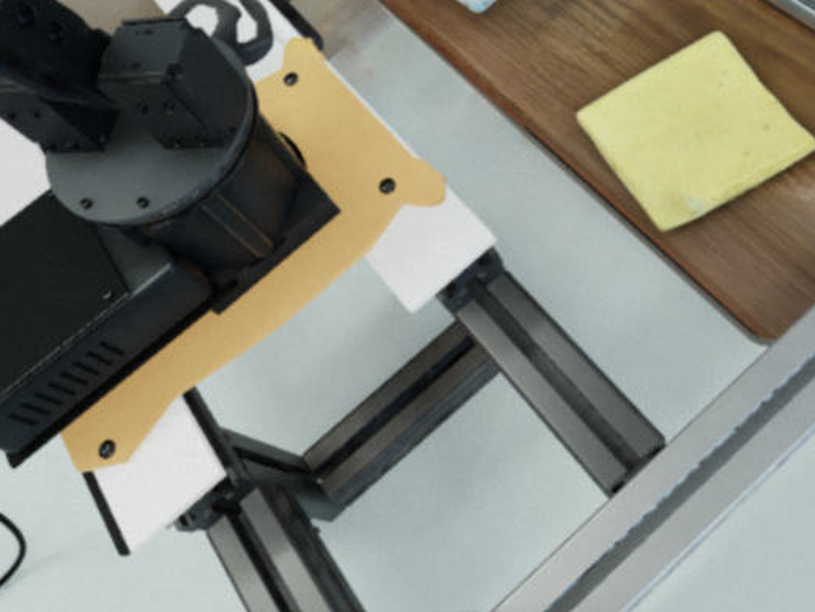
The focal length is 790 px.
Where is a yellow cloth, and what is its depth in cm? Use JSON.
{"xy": [680, 108], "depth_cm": 49.0}
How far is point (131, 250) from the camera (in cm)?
36.7
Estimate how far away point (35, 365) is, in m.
0.347
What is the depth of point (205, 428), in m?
0.387
